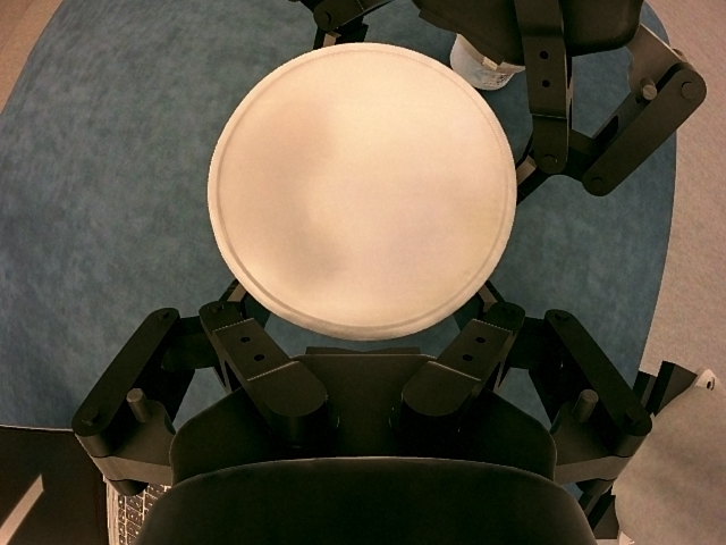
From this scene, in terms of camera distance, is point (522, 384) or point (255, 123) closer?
point (255, 123)

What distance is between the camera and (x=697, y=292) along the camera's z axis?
957 millimetres

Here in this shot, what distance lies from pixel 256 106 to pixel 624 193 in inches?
10.46

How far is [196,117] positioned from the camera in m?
0.21

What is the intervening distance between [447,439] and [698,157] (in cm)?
181.9

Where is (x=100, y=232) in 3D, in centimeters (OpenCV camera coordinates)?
(-20.2, -3.1, 21.3)

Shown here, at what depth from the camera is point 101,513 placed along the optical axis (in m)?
0.20

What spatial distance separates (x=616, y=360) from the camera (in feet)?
0.69

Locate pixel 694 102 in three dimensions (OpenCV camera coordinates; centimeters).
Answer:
(9.3, -4.7, 5.7)

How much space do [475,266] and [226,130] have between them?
9.3 centimetres

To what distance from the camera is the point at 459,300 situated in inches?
4.11

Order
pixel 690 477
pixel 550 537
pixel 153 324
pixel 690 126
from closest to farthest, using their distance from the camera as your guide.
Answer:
pixel 550 537 → pixel 153 324 → pixel 690 477 → pixel 690 126

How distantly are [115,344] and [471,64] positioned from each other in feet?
1.05

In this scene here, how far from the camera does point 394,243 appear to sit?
105mm

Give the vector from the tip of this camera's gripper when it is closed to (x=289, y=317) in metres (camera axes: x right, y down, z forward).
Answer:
(-0.022, 0.010, -0.053)

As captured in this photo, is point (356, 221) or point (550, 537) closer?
point (550, 537)

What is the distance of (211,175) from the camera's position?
0.10 metres

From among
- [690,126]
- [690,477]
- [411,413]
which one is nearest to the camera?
[411,413]

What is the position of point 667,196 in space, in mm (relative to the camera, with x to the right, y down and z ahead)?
(265, -66, 215)

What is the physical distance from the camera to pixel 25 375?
0.688 ft

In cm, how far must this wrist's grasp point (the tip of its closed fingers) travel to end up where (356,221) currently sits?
5.6

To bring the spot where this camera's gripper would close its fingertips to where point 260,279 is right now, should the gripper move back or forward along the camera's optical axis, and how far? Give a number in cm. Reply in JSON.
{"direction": "back", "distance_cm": 5.2}

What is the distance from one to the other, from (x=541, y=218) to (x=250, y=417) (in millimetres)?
218

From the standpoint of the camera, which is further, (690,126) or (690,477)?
(690,126)

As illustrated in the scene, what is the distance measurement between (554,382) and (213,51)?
11.79 inches

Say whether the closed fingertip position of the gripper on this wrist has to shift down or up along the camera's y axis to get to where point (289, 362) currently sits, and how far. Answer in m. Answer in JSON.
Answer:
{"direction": "down", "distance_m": 0.017}

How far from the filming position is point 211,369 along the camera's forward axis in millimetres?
211
